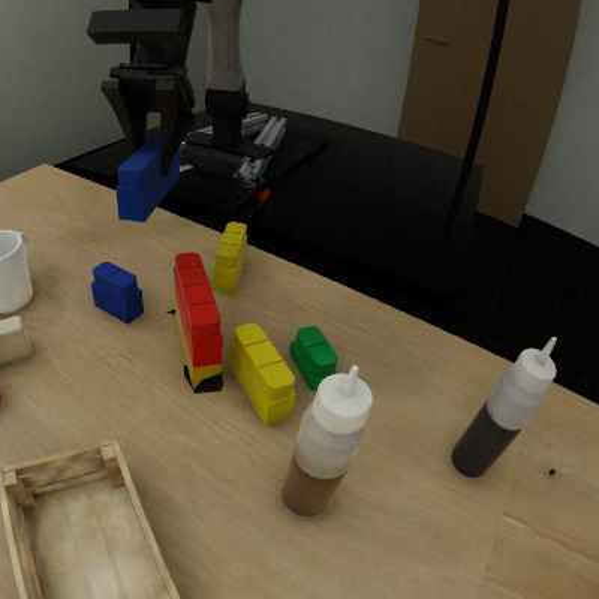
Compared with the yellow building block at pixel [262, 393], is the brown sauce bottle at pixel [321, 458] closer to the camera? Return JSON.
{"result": true}
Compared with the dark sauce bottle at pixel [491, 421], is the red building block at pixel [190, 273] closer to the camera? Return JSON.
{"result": false}
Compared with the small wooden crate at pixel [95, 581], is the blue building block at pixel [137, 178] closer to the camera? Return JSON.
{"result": false}
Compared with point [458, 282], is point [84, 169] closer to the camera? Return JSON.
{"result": false}
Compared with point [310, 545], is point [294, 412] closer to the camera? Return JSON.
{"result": false}
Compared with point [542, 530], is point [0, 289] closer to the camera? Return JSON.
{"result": false}
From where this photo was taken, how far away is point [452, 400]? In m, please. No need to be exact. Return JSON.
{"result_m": 0.51}
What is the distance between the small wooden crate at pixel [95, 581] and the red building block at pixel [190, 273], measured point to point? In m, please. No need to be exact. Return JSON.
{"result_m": 0.32}
